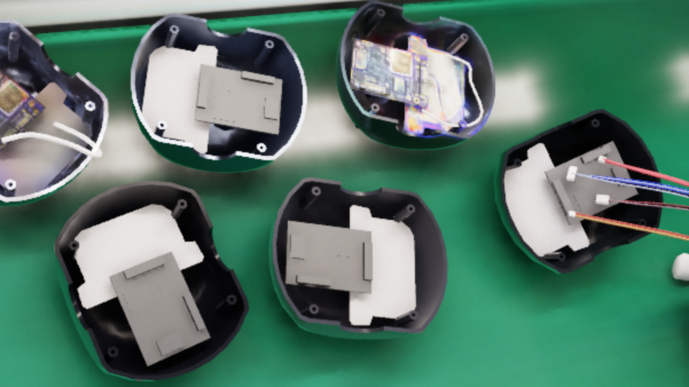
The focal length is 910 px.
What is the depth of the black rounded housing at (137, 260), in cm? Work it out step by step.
Physical size ≈ 11.2 cm
Edge pixels: (105, 191), (189, 371)
Size in pixels = √((189 - 105)² + (371 - 191)²) = 199 px
Depth = focal length × physical size / size in pixels = 910 × 11.2 / 199 = 51.2 cm
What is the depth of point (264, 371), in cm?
54.5
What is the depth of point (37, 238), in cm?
54.0
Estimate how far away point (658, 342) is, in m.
0.624
